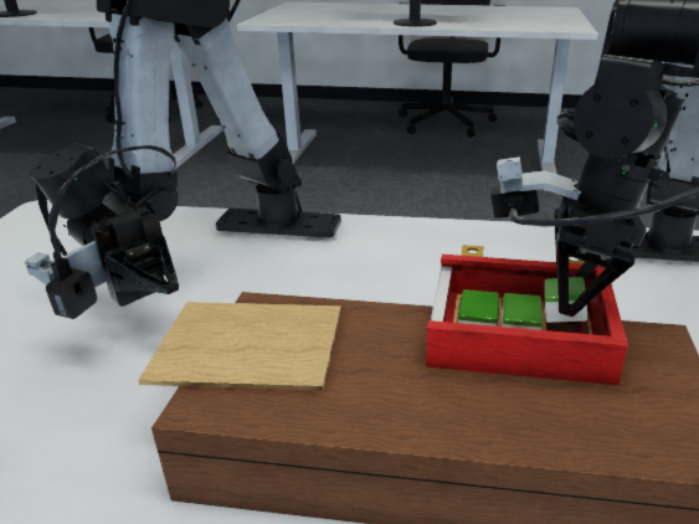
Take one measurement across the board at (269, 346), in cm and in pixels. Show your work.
True size: about 16.8 cm
Edge pixels: (161, 343), (332, 348)
Size in the image = sqrt((332 - 161)^2 + (348 - 343)^2) = 171 px
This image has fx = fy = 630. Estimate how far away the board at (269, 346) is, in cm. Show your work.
Depth = focal length * true size / size in the image = 630 * 16.8 / 171 = 61.9 cm
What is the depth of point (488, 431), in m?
0.523
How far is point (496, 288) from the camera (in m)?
0.693
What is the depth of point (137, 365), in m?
0.743
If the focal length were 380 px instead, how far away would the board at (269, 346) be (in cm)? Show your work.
Depth = focal length * true size / size in the image = 380 * 16.8 / 171 = 37.3 cm
